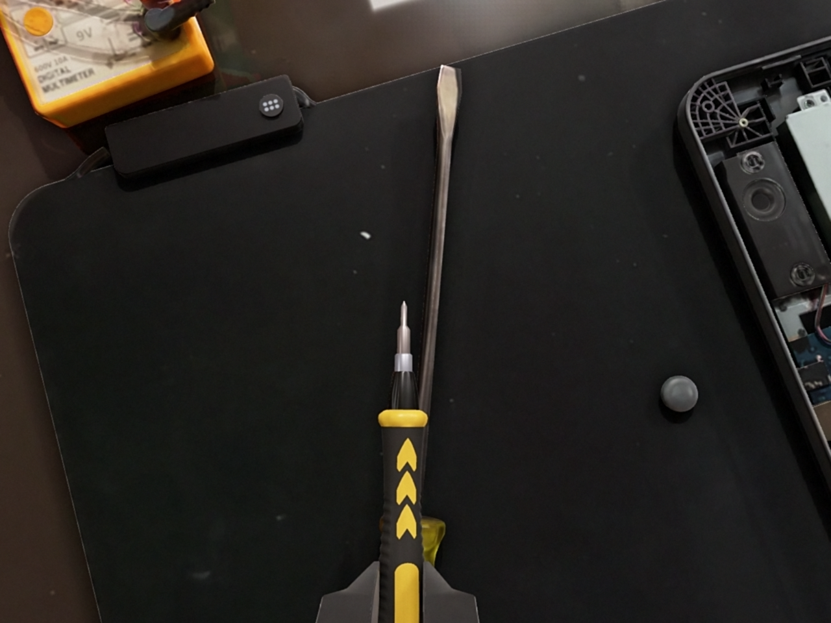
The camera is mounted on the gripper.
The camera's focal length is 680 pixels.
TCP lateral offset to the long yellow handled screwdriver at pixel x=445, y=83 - right: 16 millimetres
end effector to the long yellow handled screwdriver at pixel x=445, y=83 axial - 84 millimetres
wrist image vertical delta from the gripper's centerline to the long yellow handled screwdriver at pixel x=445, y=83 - up: 160 millimetres
